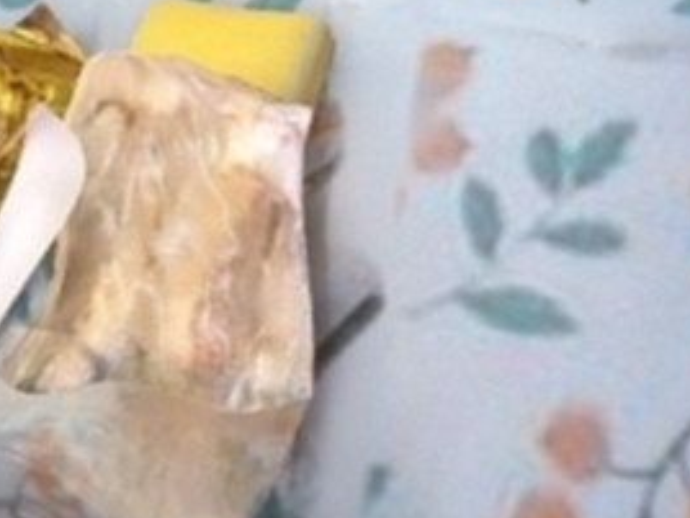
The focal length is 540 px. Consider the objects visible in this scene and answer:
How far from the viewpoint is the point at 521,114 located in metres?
0.17

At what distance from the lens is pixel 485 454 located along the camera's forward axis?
0.533 feet

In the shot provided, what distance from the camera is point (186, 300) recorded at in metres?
0.13

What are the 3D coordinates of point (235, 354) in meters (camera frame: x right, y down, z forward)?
(-0.027, 0.021, 0.128)

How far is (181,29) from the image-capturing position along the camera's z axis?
178 mm

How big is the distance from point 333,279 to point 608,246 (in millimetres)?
83

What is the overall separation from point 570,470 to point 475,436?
1.00 inches

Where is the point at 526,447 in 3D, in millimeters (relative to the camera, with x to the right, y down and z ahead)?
(49, 51, 160)

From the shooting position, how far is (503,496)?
160 mm

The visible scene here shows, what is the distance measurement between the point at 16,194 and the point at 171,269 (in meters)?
0.04

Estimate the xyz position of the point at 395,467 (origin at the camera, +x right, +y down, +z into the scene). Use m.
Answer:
(0.013, 0.060, 0.168)

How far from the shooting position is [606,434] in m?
0.16

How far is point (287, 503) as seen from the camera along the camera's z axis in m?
0.17

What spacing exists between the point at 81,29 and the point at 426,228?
0.580ft

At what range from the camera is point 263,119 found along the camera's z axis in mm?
143

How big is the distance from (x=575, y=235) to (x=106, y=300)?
0.434ft

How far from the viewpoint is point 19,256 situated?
10.8 cm

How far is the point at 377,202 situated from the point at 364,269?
0.02 metres
